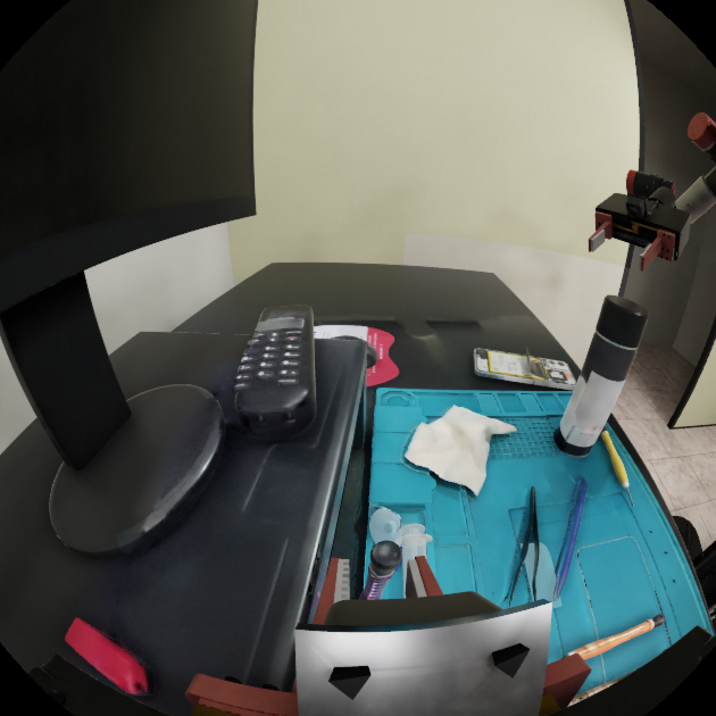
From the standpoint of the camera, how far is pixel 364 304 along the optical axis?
0.67m

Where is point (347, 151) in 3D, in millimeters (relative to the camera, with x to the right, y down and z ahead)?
(-34, -644, 842)

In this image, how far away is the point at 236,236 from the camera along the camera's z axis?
3.368 ft

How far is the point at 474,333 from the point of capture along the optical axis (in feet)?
1.80

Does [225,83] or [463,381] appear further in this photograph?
[463,381]

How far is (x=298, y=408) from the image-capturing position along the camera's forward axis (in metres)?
0.17

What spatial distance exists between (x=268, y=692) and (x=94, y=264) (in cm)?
17.5

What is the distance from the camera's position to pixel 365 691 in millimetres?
19

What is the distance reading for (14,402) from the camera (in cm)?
30.9

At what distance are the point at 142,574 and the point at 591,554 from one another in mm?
311

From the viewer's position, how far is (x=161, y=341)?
11.31 inches

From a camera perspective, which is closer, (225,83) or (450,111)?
(225,83)

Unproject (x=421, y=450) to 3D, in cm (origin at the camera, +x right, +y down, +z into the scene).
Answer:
(5.7, 8.3, 27.2)

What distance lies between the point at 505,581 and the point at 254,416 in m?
0.21

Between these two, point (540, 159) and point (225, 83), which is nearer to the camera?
point (225, 83)

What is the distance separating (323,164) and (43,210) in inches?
38.21

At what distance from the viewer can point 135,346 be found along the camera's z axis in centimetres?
27.9
